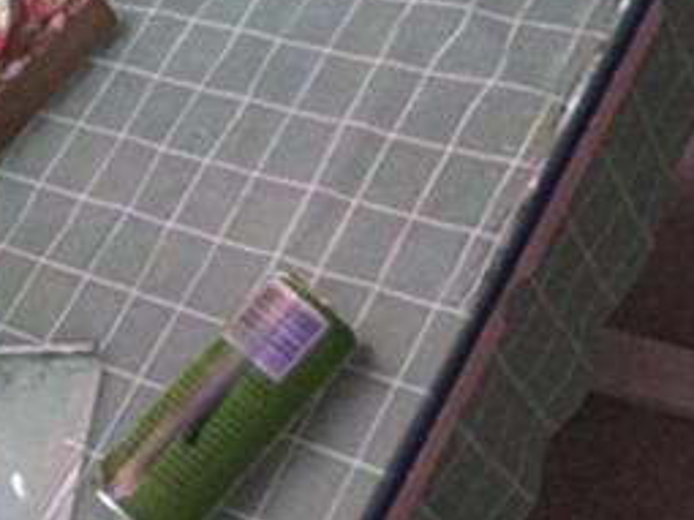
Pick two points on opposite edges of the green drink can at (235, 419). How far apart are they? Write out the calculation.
Real span ≈ 5.8 cm
Edge pixels: (182, 371), (269, 450)
Apparent span = sqrt((269 - 182)^2 + (450 - 371)^2) = 118 px
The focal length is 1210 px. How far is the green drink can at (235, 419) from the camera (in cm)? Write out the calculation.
Depth = focal length * real span / apparent span = 1210 * 5.8 / 118 = 59.5 cm
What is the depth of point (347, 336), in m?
0.61
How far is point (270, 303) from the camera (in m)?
0.60
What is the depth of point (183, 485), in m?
0.59
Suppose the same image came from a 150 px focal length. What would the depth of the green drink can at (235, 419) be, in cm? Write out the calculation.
Depth = focal length * real span / apparent span = 150 * 5.8 / 118 = 7.4 cm
